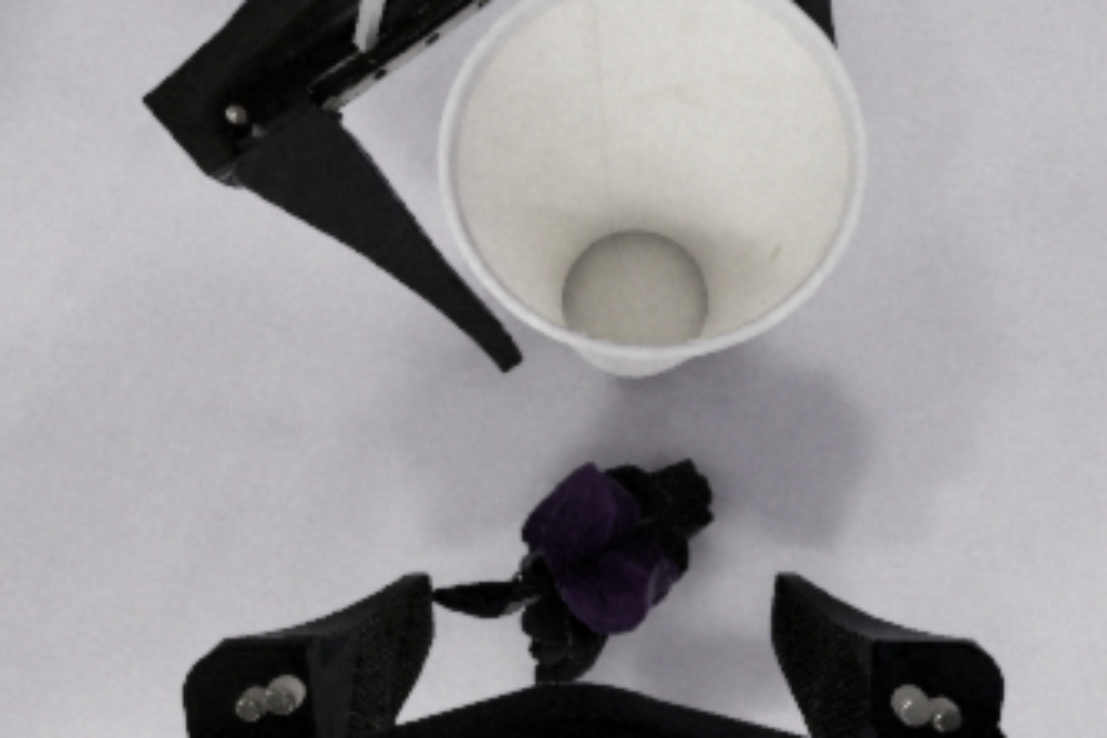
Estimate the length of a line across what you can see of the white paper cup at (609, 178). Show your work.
Physical size ~ 8.7 cm
Edge pixels: (462, 253), (843, 62)
Size in the image = sqrt((843 - 462)**2 + (253 - 62)**2) = 426 px
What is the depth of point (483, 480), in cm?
24.0
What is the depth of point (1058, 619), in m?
0.234
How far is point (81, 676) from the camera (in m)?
0.234
